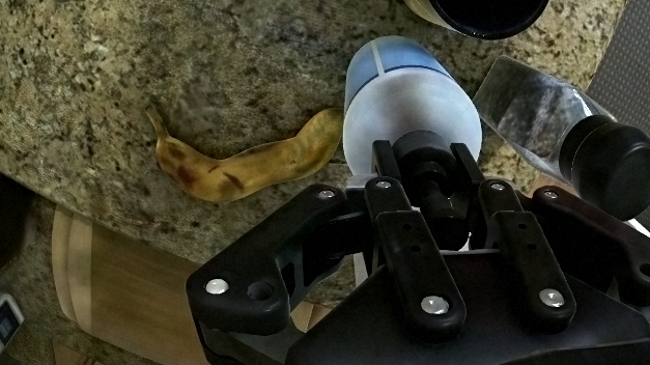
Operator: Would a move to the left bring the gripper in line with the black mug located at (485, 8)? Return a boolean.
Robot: false
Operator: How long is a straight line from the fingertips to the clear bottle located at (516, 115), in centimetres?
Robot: Looks like 12.0 centimetres.
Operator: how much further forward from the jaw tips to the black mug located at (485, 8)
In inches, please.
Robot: About 5.8 inches.
